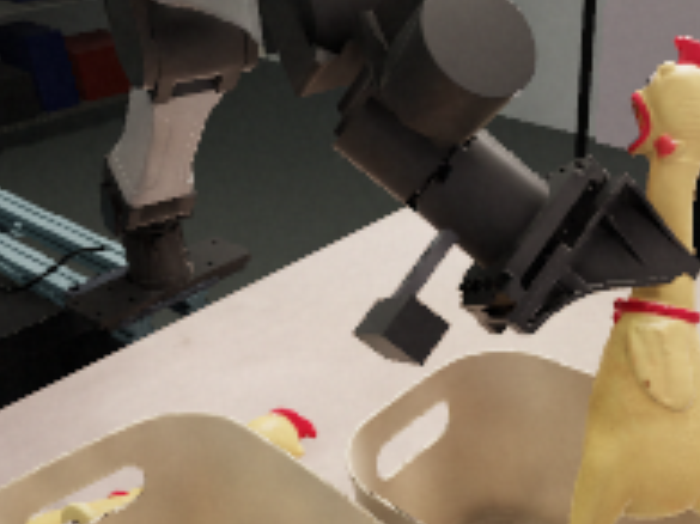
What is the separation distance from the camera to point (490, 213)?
45.2 centimetres

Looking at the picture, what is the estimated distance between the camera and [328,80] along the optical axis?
1.567 feet

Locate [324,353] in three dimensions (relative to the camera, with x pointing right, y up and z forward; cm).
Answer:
(-2.1, -9.4, 88.9)

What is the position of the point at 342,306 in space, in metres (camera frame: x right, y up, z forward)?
(-0.003, -0.051, 0.971)

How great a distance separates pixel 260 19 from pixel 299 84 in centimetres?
5.6

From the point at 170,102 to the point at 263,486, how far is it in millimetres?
329

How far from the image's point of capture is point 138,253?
958 mm

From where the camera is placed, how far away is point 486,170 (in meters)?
0.452

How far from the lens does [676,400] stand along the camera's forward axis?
0.449m

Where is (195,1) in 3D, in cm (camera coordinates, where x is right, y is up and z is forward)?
(-9.3, 16.3, 60.6)

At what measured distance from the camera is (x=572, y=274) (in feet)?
1.491

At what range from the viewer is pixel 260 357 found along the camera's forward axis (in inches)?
35.19

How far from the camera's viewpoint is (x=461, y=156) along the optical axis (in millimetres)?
450

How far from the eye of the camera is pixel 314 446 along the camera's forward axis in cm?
75.6

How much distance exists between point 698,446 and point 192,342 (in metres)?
0.591

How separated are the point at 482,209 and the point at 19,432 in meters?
0.541
